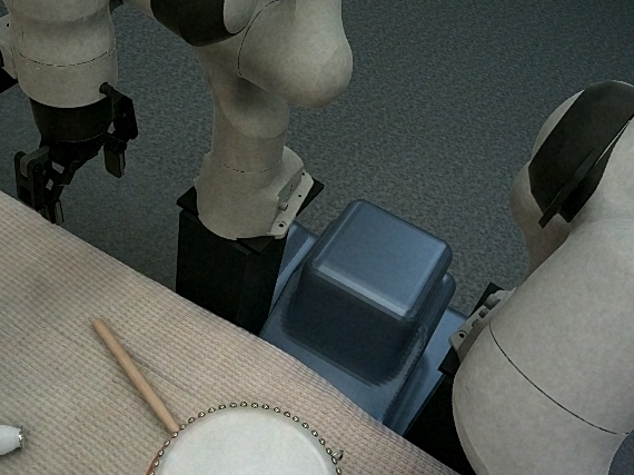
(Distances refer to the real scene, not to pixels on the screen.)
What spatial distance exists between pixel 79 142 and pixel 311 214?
1554 millimetres

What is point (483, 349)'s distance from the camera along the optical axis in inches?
18.16

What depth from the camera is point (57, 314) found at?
38.74 inches

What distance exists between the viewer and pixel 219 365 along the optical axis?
0.98 metres

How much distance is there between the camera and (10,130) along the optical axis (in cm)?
220.5

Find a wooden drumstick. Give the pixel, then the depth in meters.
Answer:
(132, 369), 0.934 meters

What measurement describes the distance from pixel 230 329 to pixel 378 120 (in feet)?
5.56

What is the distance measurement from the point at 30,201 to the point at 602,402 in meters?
0.53

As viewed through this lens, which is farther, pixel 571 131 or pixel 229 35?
pixel 229 35

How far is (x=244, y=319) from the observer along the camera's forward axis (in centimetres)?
131.4

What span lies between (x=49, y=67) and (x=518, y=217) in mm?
536

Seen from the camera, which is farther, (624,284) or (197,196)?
(197,196)

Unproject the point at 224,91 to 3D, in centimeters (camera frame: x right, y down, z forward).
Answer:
(-12.7, -19.9, 95.2)

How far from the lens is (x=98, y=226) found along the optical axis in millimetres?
2028

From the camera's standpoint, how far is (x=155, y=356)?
3.178 ft

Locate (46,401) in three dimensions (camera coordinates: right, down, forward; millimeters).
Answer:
(-356, 215, 902)

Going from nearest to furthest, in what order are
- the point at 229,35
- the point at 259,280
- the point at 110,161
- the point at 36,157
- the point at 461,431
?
the point at 461,431
the point at 229,35
the point at 36,157
the point at 110,161
the point at 259,280

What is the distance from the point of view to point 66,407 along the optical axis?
901mm
